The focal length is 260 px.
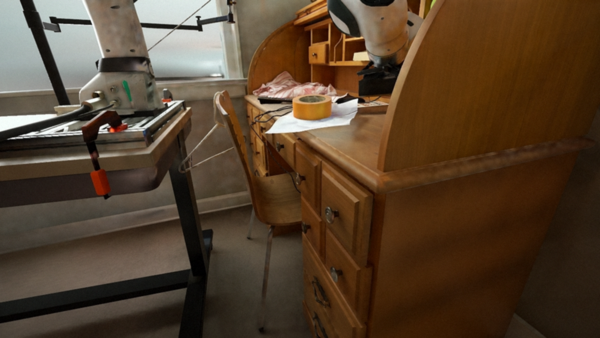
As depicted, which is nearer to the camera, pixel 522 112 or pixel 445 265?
pixel 522 112

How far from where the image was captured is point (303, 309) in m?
0.956

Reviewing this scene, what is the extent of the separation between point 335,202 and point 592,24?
0.526 meters

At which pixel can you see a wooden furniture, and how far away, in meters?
(320, 14), 1.099 meters

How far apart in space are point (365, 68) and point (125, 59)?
0.610 metres

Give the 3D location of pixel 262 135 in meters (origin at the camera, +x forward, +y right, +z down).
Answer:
(1.218, -0.177, -0.157)

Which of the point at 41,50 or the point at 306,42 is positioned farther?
the point at 306,42

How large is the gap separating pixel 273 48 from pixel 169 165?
99.0 cm

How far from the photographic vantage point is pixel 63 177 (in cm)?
50.2

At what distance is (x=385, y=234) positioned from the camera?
43.4cm

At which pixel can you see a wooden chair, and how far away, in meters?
(268, 199), 1.060 meters

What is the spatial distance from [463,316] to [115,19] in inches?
44.75

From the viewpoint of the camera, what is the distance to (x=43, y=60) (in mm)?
880

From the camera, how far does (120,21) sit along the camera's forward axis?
0.638 meters

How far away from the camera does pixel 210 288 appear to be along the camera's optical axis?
3.628 ft

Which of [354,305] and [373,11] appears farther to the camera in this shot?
[354,305]

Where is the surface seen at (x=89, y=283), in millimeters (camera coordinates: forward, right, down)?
(1150, -944, 515)

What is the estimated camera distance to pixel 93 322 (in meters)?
0.975

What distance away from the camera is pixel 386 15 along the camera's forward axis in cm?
43.8
